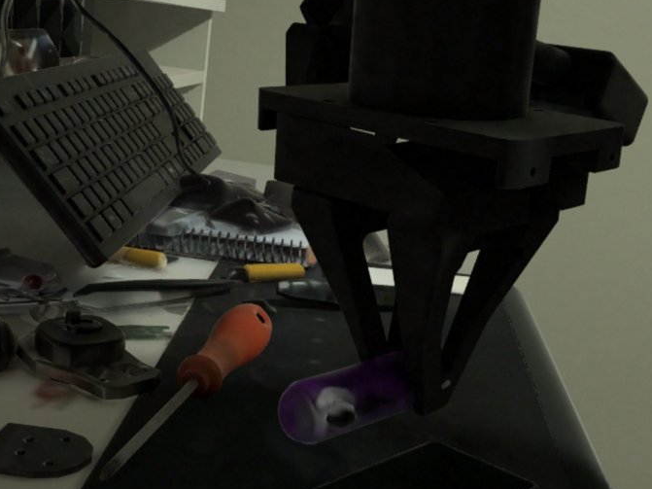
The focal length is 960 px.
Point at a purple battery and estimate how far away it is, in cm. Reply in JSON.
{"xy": [320, 410], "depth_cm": 28.1}
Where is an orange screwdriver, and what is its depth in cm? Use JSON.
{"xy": [235, 332], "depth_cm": 51.8}
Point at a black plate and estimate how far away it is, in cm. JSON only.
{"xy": [23, 450], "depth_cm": 40.2}
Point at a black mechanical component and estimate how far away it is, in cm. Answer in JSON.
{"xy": [69, 350], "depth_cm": 48.5}
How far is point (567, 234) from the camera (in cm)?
178.9
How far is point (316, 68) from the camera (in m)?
0.50
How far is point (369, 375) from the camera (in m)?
0.30
